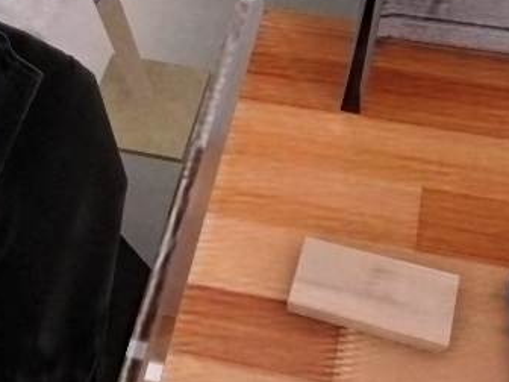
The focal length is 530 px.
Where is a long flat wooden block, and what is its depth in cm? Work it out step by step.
Pixel: (391, 294)
Opposite edges: (295, 274), (452, 315)
Span in pixels = √((452 - 295)² + (315 - 274)²) = 162 px
Physical span ≈ 5.9 cm
Distance = focal length · physical span / span in pixels = 530 · 5.9 / 162 = 19.3 cm
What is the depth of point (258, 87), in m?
0.251
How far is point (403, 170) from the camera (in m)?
0.231
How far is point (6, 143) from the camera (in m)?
0.244
